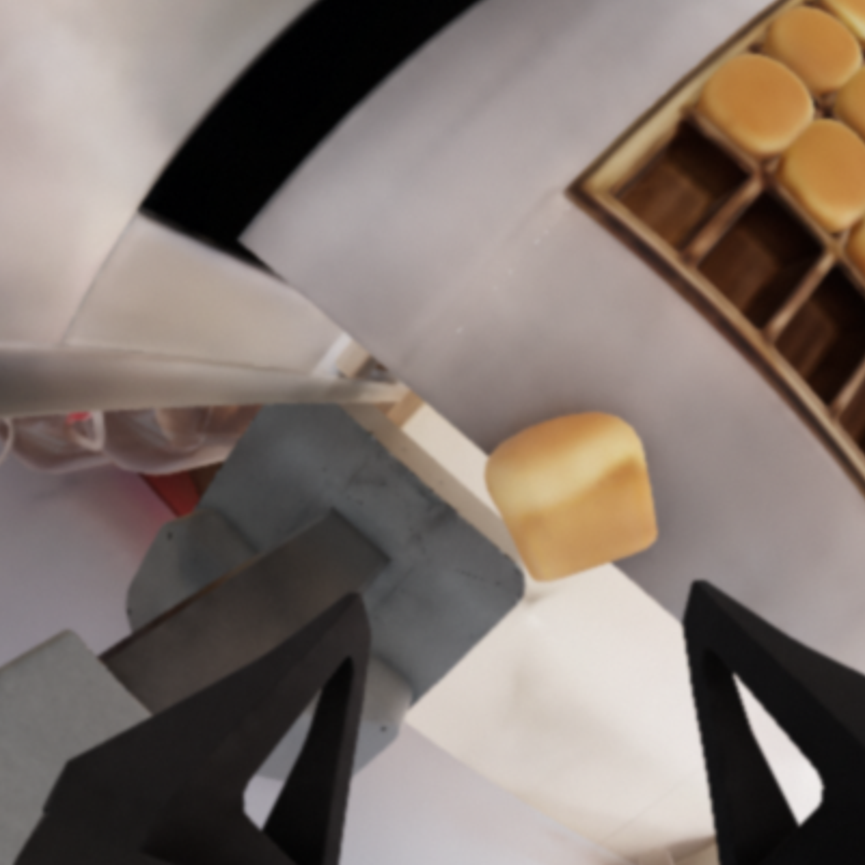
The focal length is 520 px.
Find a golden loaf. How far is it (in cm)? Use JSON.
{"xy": [581, 490], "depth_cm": 16.9}
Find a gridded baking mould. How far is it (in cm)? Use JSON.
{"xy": [697, 210], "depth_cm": 22.5}
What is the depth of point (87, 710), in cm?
21.5
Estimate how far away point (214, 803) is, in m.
0.050
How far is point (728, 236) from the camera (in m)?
0.227
